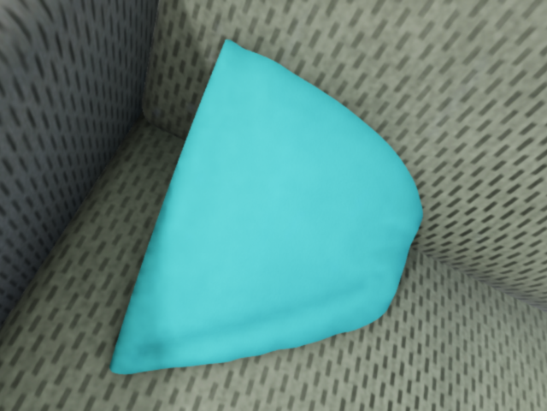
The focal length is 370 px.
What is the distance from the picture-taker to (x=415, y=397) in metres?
0.34

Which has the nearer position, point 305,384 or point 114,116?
point 305,384

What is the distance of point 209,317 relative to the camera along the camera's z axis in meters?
0.27

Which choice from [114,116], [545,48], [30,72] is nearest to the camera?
[30,72]

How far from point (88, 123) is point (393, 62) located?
0.24 meters

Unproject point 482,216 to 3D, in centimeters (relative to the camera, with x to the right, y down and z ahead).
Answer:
(18.6, 0.9, 33.9)

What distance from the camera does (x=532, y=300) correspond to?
1.393 feet

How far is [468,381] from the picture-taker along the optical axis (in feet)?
1.20

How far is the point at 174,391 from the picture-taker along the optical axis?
272 millimetres

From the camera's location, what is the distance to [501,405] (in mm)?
368

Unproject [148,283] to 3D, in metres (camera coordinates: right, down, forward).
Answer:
(-0.091, 0.057, 0.265)

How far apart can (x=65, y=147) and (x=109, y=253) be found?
9.4 centimetres

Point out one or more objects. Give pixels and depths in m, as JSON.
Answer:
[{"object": "teal cushion", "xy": [283, 175], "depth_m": 0.274}]

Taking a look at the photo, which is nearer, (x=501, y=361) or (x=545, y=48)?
(x=545, y=48)

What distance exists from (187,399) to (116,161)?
8.92 inches

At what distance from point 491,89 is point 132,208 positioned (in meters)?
0.30

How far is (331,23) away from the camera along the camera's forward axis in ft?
0.83

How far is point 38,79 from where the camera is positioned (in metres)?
0.20
